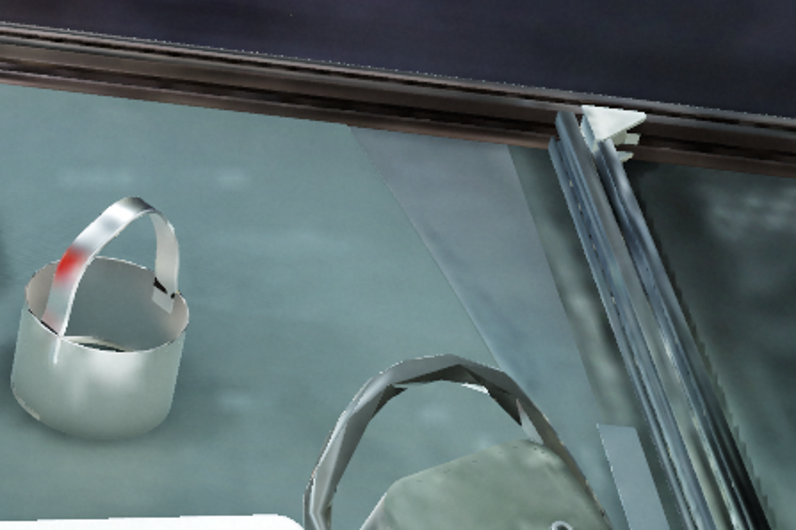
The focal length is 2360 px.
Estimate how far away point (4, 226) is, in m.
0.88
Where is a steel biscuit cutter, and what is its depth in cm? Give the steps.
Position in the image: (68, 303)
Opposite edges: (86, 437), (123, 197)
Span in the image = √((123 − 86)² + (437 − 197)²) = 243 px
True span ≈ 8.0 cm
Depth = focal length × true span ÷ span in the image = 2360 × 8.0 ÷ 243 = 77.7 cm
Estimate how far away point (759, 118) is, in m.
1.03
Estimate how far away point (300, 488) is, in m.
0.77
